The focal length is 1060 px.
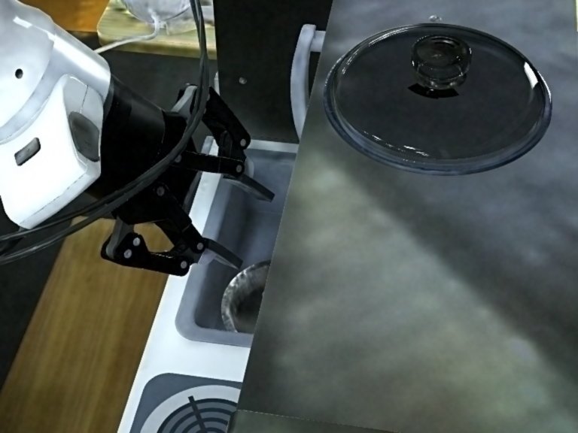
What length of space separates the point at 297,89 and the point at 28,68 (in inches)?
7.40

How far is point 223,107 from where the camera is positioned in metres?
0.750

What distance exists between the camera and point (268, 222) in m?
1.130

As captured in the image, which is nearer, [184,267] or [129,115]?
[129,115]

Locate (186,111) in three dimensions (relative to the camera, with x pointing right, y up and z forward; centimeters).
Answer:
(-7.2, 7.3, 74.1)

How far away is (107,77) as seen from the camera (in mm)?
663

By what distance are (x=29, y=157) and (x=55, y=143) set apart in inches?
0.80

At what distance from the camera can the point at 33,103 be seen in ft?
2.052

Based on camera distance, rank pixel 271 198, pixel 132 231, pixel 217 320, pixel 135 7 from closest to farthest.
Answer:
pixel 132 231 → pixel 271 198 → pixel 217 320 → pixel 135 7

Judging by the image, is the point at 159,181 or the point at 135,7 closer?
the point at 159,181

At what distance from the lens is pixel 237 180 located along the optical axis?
77.5 centimetres

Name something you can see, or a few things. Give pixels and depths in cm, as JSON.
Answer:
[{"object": "glass pot lid", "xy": [427, 98], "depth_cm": 55.3}]

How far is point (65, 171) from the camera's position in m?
0.609

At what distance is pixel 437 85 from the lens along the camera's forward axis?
558mm

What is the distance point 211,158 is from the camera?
74.4 cm

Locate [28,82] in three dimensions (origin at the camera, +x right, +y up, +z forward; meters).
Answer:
(-0.151, 0.078, 0.618)

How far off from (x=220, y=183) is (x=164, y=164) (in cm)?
40.1

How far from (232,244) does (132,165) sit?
0.404m
